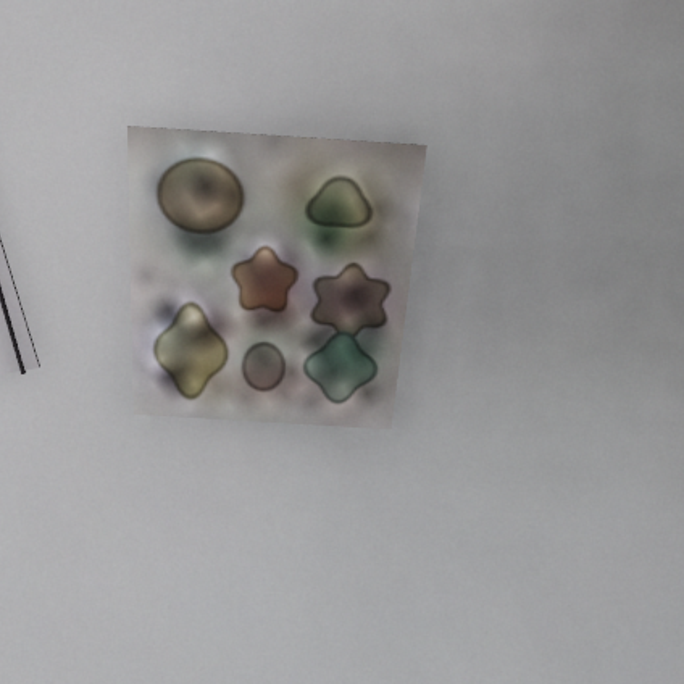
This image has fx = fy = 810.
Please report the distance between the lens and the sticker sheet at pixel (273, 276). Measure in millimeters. 208 mm.
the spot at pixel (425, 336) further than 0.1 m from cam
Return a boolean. True
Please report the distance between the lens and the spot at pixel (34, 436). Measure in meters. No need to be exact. 0.22 m.
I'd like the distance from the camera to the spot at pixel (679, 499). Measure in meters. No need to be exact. 0.24 m.
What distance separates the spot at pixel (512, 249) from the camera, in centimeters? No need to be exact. 21 cm.
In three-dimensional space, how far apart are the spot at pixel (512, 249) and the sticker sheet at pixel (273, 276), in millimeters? 61 mm.
